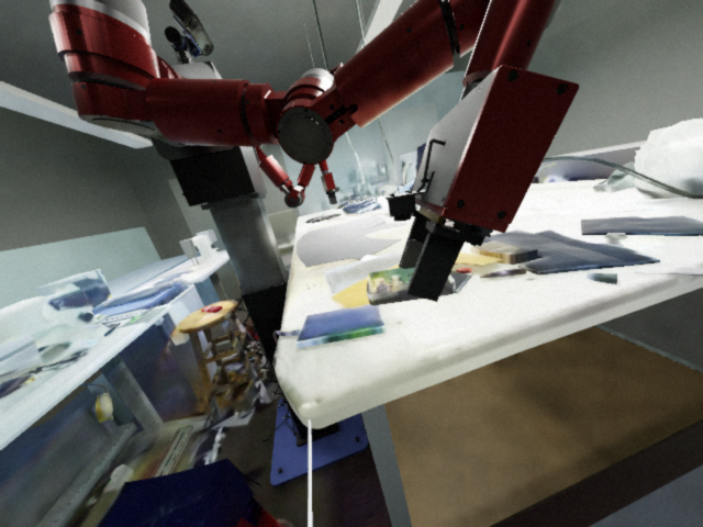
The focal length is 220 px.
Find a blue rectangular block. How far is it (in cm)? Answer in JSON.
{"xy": [366, 318], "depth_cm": 33.8}
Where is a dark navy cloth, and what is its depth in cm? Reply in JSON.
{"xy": [571, 258], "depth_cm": 37.9}
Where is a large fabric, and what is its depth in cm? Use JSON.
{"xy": [312, 250], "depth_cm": 87.5}
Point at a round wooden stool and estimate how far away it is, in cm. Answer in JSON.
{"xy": [229, 309], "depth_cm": 123.6}
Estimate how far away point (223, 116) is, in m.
0.310
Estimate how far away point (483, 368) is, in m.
0.984
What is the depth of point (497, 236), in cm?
56.1
